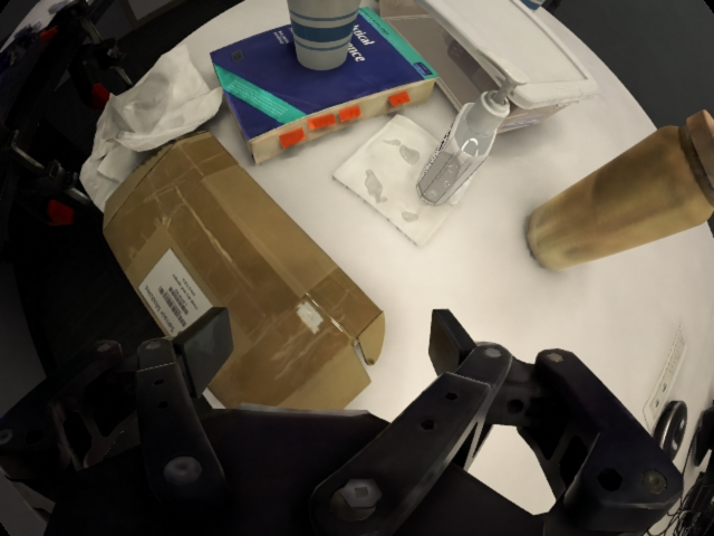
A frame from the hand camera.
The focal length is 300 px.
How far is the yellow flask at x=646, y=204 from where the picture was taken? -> Around 15.9 centimetres.
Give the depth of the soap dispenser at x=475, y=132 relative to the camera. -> 21.9 centimetres from the camera.
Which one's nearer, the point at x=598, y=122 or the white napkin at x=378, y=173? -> Looks like the white napkin at x=378, y=173.
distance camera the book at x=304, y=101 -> 28.2 centimetres, roughly.
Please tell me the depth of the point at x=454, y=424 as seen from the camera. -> 4.4 centimetres, roughly.
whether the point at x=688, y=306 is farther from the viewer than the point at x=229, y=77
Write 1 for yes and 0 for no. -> 1
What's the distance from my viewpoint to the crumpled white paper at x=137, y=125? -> Maybe 27.5 centimetres.
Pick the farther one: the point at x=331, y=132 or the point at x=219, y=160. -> the point at x=331, y=132
